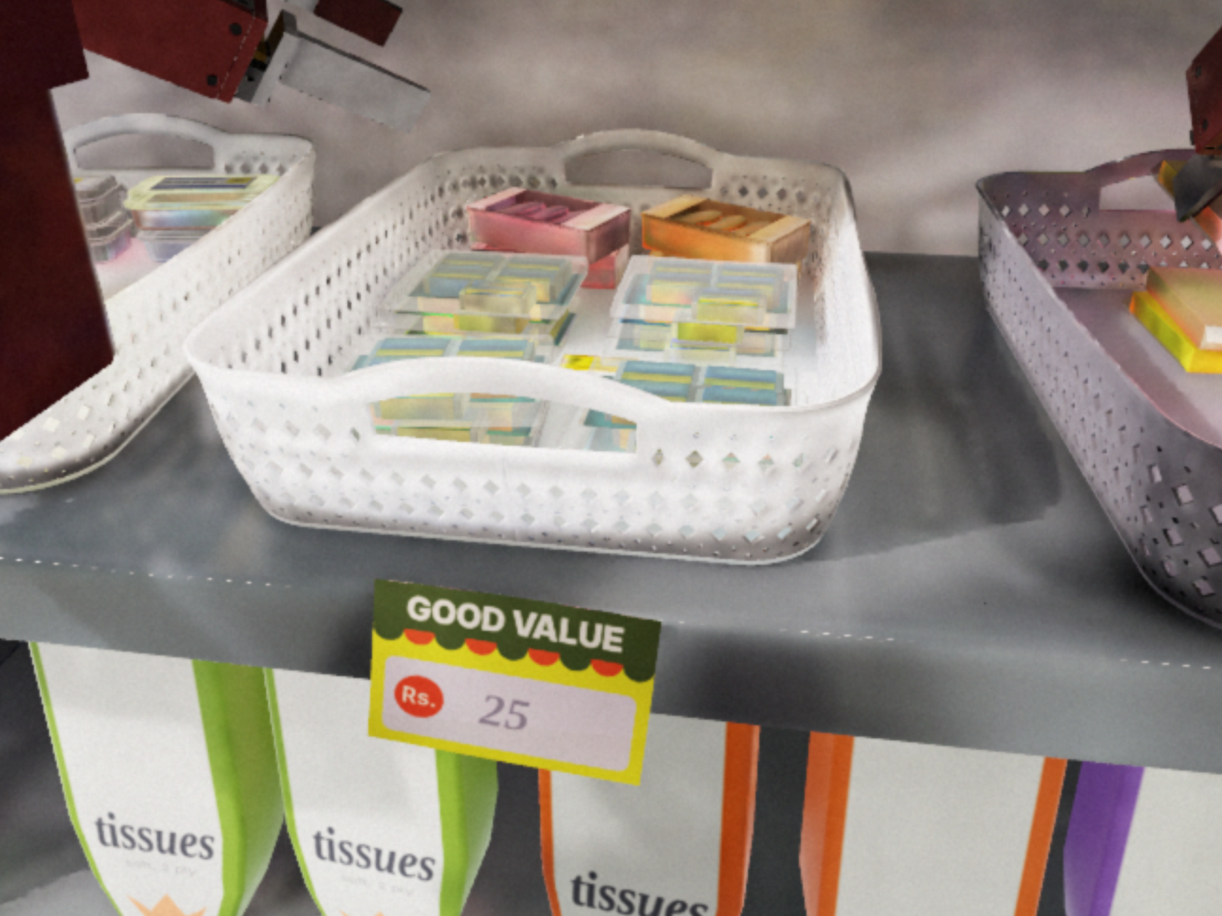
Give me a length estimate for the price card at (461,697). In inches, please.
Answer: About 3.9 inches, I think.
Depth estimate for the price card at (461,697), please. In inches, please.
Answer: 13.4 inches or so.
Checking: how far is the eraser packet at (688,295) from my camera right now in inches?
Answer: Depth: 19.2 inches.
